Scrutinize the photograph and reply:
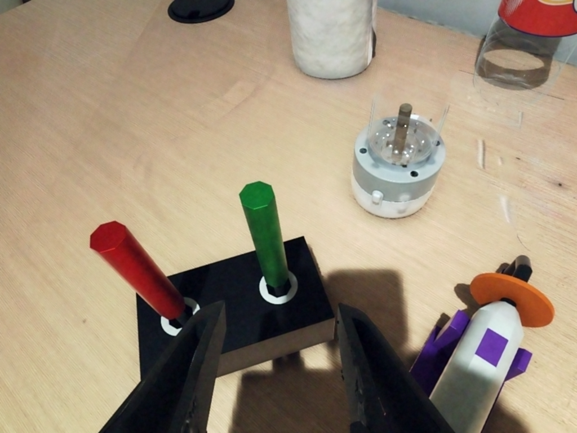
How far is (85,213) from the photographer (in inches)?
10.95

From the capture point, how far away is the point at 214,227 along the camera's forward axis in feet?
0.859

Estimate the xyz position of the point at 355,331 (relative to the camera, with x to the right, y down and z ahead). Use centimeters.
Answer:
(1.7, 3.0, 9.4)

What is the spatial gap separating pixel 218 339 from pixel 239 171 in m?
0.204

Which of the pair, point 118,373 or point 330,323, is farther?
point 118,373

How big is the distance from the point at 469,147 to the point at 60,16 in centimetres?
51.6

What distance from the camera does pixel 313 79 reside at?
0.352 metres

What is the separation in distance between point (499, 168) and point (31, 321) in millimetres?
339

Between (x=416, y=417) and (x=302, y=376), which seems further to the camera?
(x=302, y=376)

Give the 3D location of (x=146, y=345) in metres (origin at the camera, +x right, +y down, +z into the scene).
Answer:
(-0.069, 0.063, 0.178)

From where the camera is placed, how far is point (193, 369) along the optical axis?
0.251 feet

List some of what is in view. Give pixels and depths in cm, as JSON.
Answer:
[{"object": "clear bottle", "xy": [510, 80], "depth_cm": 28.4}]

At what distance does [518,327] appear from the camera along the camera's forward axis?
15.9cm

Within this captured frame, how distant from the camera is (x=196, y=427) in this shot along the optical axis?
70mm

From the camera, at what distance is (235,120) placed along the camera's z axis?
32.6 centimetres

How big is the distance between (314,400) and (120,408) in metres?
0.149

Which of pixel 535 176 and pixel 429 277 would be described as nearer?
pixel 429 277

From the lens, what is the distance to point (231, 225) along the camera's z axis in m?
0.262
